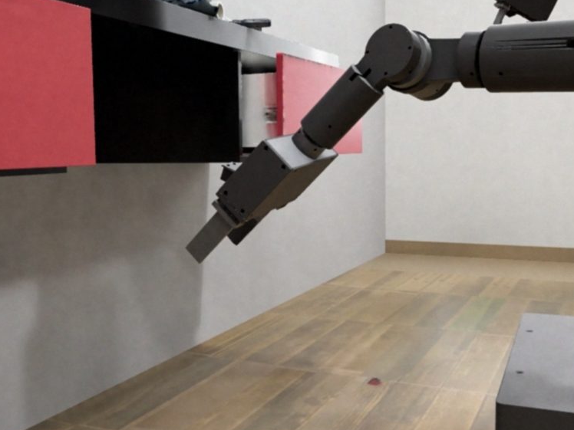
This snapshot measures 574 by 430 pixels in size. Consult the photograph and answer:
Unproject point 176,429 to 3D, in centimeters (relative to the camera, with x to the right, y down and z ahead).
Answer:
(-25.9, 50.2, 167.0)

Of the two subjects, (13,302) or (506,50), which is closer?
(506,50)

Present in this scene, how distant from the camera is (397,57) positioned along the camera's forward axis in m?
0.728

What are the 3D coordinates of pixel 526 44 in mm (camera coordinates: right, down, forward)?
(220, -158, 662)

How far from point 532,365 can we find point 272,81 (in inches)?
34.72

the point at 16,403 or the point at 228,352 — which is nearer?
the point at 16,403

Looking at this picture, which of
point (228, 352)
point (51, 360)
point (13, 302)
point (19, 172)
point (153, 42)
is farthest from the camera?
point (228, 352)

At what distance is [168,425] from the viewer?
169.7 cm

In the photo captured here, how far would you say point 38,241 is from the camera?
1.692 m

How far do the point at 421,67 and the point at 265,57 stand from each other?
3.562 feet

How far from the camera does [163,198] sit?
216.7 centimetres

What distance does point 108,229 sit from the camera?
1932mm

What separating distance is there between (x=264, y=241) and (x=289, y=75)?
1.229 m

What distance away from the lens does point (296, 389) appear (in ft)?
6.359

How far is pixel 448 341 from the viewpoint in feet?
7.876

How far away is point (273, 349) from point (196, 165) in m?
0.650

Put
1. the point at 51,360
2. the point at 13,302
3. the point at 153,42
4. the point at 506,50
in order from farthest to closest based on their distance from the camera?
the point at 51,360
the point at 13,302
the point at 153,42
the point at 506,50

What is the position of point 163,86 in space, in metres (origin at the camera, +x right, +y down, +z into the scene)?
(-0.305, -0.319, 1.754)

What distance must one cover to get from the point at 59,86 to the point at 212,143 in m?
0.704

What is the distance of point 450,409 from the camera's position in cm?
178.8

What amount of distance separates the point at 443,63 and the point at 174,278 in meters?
1.626

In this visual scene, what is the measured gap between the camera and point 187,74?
1.723 metres

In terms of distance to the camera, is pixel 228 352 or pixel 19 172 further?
pixel 228 352
